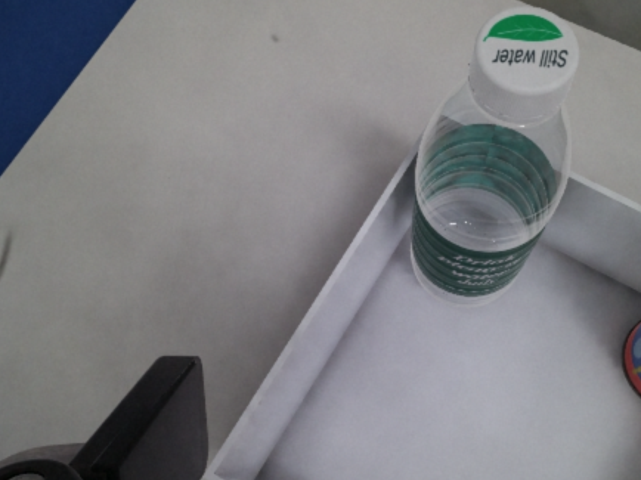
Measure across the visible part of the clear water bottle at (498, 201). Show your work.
Real span ≈ 5.5 cm
Opposite edges: (415, 179), (550, 216)
Apparent span = √((550 − 415)² + (216 − 179)²) = 140 px
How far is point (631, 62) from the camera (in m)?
0.425
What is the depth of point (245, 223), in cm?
38.8
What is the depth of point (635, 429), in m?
0.352
